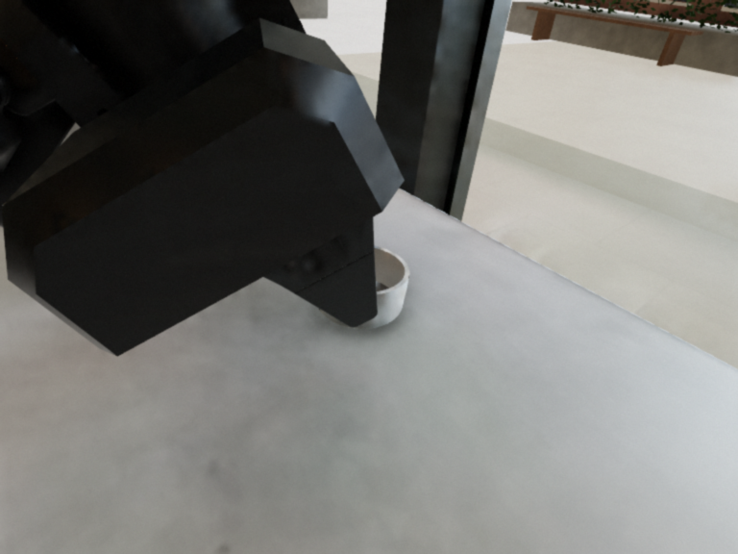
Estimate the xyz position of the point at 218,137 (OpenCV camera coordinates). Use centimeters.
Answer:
(-2.0, -1.8, 6.1)

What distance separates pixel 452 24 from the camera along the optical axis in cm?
28.2

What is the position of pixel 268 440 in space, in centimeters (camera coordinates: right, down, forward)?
(-3.2, 5.1, 14.5)

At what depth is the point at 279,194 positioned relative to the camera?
0.067 meters

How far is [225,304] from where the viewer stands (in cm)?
19.8

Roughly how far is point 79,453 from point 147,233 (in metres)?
0.106

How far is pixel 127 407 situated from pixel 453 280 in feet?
0.488

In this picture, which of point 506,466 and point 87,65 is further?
point 506,466

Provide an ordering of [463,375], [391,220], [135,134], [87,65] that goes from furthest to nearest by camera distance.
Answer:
[391,220], [463,375], [87,65], [135,134]

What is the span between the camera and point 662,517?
0.135 meters

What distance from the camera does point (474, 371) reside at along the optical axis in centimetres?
17.8

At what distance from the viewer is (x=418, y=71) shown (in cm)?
29.9

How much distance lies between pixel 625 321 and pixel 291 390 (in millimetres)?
155

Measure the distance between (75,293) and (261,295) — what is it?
136mm

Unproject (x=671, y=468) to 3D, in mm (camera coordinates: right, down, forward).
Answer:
(98, 62, 149)

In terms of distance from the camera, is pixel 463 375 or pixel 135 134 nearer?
pixel 135 134

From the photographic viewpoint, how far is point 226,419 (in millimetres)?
150

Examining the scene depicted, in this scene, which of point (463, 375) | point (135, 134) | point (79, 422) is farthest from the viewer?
point (463, 375)

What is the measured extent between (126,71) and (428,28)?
22.0 centimetres

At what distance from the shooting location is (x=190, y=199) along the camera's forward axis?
6.5 cm

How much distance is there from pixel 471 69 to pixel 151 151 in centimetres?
29.9

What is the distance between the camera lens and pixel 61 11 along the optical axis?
0.350 ft

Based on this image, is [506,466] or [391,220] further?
[391,220]
